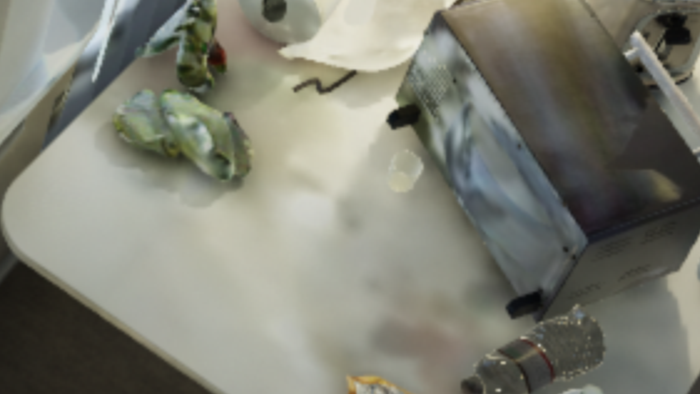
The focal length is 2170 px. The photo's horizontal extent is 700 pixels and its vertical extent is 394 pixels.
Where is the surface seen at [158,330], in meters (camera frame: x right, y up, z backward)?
(-0.220, -0.153, -2.498)

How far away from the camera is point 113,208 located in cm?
257.9

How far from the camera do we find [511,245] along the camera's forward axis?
258.3 centimetres

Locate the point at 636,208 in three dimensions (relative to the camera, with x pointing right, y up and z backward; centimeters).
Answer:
(33.4, -1.3, -252.0)

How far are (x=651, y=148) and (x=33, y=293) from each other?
1175 millimetres

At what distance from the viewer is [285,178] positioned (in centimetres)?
267.3

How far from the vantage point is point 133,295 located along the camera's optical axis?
2516 mm

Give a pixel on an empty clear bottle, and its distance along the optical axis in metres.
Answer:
(544, 342), 2.562 metres

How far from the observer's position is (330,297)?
2.59m

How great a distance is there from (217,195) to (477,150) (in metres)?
0.32

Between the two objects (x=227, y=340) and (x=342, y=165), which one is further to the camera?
(x=342, y=165)

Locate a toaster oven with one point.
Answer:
(534, 168)

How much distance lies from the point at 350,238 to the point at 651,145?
38.3cm

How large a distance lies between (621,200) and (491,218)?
162 millimetres

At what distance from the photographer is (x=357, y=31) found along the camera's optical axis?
2845mm

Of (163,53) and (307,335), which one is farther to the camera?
(163,53)

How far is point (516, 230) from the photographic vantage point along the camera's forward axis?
2.56 metres

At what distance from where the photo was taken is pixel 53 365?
3303mm
